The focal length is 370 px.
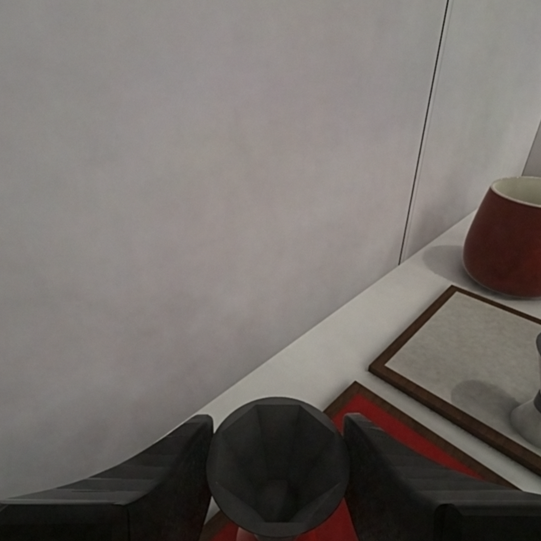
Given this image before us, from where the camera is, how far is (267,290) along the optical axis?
0.808ft

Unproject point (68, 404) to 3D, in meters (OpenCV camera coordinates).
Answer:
(-0.094, 0.062, 0.172)

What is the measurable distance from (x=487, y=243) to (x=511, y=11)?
0.224m

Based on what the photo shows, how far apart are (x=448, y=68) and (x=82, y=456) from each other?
37.6cm

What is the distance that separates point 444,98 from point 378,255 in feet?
0.478

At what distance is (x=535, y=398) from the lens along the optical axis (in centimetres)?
20.9

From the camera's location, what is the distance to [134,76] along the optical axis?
0.141 meters

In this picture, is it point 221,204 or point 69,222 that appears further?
point 221,204

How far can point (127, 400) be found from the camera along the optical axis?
7.72 inches

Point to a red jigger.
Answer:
(291, 471)

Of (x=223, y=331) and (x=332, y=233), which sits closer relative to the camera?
(x=223, y=331)

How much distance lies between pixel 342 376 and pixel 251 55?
205 millimetres

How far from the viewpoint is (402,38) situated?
0.248 meters

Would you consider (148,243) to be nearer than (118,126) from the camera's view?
No

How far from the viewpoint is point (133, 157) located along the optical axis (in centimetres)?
15.2

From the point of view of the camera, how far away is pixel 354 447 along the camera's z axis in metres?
0.102

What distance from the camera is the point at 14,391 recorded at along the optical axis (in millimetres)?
153

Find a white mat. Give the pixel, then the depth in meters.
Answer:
(435, 358), 0.266 meters

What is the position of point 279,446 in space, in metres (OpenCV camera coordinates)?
(0.003, 0.060, 0.126)
